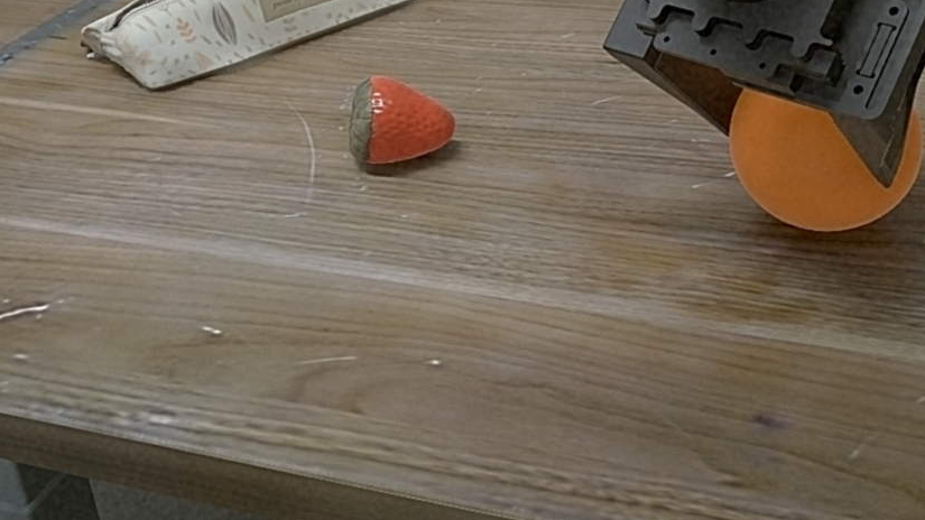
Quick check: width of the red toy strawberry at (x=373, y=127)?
49 millimeters
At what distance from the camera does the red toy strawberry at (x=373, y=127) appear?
574 millimeters
